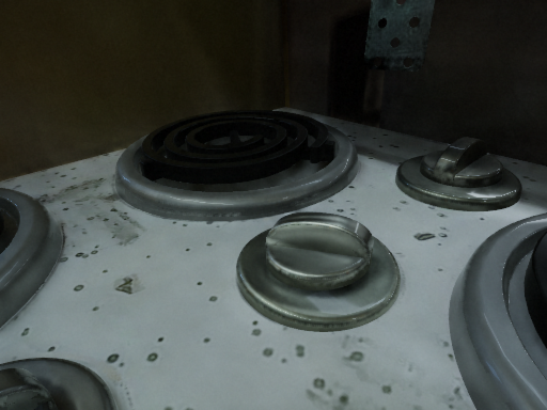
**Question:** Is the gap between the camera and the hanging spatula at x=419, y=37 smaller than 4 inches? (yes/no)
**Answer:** No.

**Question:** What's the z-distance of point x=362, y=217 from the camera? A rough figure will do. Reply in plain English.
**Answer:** I'd estimate 6 inches.

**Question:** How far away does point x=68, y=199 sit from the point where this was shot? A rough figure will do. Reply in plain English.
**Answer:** Roughly 7 inches.

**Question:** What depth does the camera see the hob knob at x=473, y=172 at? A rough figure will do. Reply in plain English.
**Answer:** About 6 inches from the camera.

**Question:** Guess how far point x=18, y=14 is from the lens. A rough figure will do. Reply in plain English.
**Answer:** About 8 inches.

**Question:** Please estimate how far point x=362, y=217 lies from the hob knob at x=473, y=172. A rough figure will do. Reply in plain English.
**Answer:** Roughly 2 inches.

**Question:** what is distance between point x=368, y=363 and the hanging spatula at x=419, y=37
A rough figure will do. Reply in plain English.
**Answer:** Just about 5 inches.

